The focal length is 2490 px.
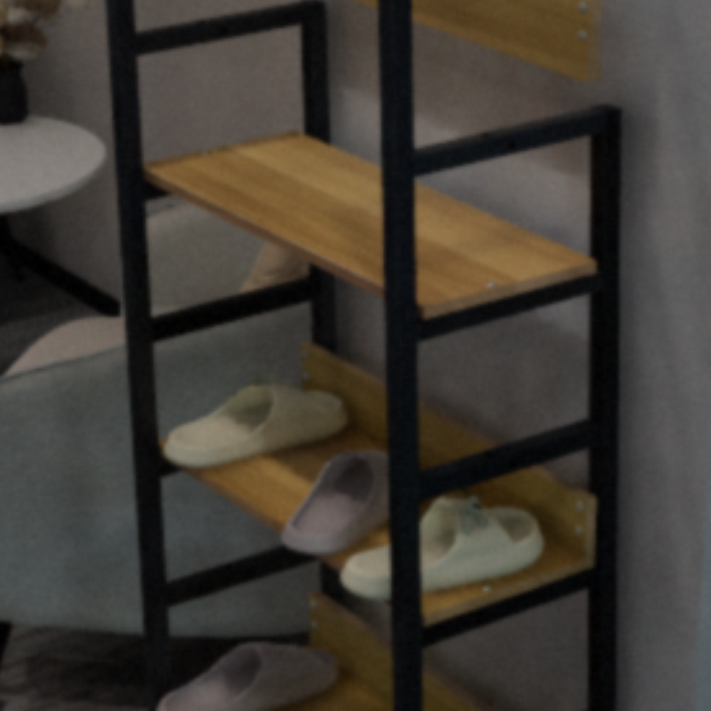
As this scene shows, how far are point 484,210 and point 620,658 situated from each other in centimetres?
55.6

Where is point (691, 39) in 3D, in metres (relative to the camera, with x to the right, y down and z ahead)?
(0.350, -0.329, 2.598)

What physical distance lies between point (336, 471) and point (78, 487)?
779mm

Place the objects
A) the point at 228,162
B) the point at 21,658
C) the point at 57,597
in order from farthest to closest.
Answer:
the point at 21,658 > the point at 57,597 > the point at 228,162

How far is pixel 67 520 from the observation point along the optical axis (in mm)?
3737

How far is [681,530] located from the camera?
2.800 metres

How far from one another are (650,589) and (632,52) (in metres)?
0.627

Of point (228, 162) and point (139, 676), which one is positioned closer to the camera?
point (228, 162)

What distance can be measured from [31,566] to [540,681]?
998 millimetres

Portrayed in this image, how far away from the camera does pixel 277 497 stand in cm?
303.5

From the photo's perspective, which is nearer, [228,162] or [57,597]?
[228,162]

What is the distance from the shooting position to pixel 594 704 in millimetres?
2958

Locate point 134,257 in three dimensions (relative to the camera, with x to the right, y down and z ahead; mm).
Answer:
(-272, -121, 3067)

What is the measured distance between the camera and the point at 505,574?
9.287 ft

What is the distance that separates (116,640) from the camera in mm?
4105

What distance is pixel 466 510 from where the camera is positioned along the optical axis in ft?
9.251

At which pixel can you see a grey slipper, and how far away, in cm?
(356, 487), 302.5 cm

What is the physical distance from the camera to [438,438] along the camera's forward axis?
3.069 meters
